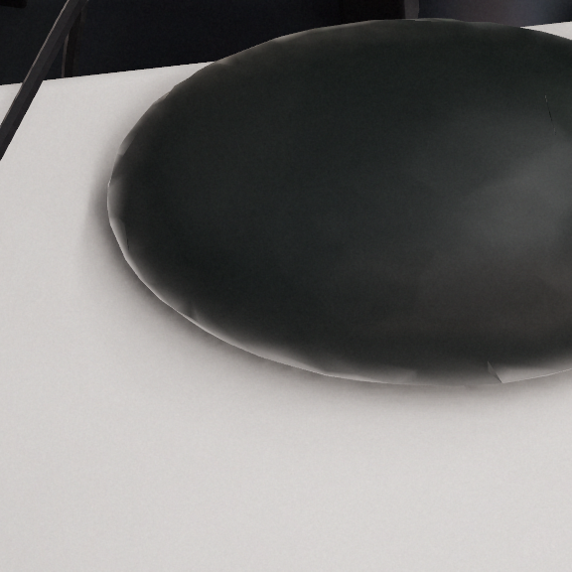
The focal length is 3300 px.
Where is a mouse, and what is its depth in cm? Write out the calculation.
Pixel: (442, 199)
Edges: (421, 385), (436, 17)
Size in pixels = √((436 − 421)² + (385 − 17)²) = 368 px
Actual size ≈ 5.6 cm
Distance from the camera = focal length × actual size ÷ size in pixels = 3300 × 5.6 ÷ 368 = 50.2 cm
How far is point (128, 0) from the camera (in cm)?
127.1
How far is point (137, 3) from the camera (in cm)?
127.0
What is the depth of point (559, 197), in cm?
48.5
